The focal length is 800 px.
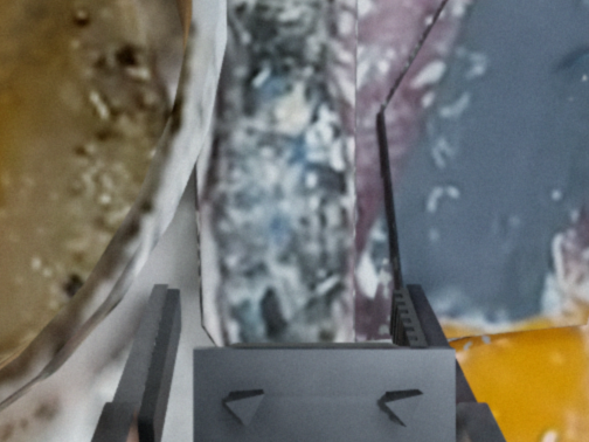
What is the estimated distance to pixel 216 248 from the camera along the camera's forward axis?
19.6 centimetres

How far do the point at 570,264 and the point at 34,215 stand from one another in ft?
0.471

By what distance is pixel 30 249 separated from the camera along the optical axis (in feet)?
0.671

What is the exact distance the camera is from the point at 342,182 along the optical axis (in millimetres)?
201

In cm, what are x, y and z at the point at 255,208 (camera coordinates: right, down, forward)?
(-1.0, -0.3, 19.9)

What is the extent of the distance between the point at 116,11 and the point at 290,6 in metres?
0.047

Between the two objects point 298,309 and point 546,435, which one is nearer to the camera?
point 298,309

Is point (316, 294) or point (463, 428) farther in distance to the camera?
point (316, 294)

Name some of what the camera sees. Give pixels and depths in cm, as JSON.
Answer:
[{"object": "dark blue-grey flat shard", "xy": [482, 81], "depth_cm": 22.3}]

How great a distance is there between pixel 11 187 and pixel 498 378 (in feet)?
0.460

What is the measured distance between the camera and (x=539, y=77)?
22.4cm

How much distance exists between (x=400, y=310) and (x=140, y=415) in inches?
2.73

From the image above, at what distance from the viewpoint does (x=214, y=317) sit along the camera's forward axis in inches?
7.63

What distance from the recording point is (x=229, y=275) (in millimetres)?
195

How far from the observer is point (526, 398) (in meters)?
0.218

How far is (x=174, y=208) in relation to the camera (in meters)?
0.159

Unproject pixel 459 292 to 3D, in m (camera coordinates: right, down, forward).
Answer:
(0.044, 0.019, 0.216)
